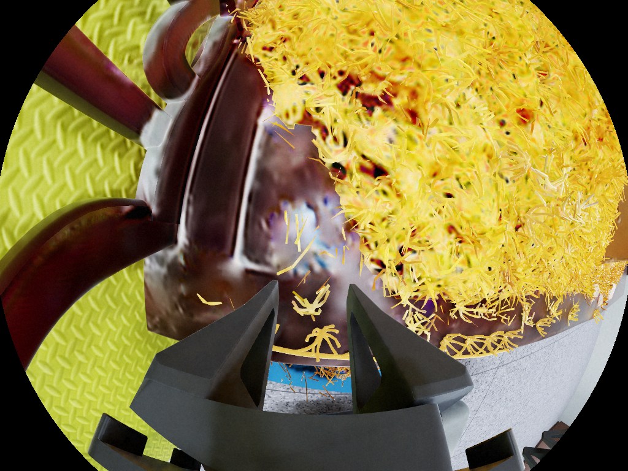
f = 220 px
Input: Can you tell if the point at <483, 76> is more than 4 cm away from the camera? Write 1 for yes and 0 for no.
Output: 1
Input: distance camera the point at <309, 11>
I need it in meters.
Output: 0.09 m
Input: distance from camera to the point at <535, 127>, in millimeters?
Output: 77 mm
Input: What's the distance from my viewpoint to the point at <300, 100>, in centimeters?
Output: 13 cm
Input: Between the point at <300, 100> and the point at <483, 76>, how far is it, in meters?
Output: 0.13 m
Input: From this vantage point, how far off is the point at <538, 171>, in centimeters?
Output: 7 cm
